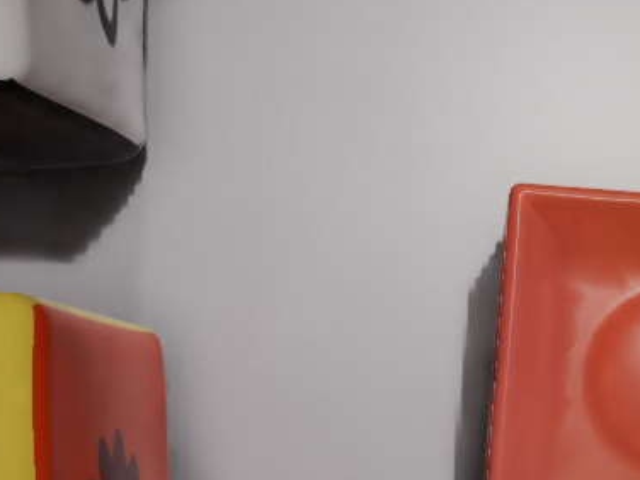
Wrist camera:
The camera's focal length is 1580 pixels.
Looking through the camera, the spot at pixel (479,479) is about ten inches away.
The spot at pixel (89,68) lies at roughly nine inches from the camera.
Measured from the camera, the spot at pixel (414,67) is eleven inches away.
The straight-line distance between the spot at pixel (256,0) and the spot at pixel (89,68) is two inches.
As far as I can tell, the spot at pixel (334,429) is ten inches from the camera.
Measured from the camera, the spot at pixel (256,0) is eleven inches away.
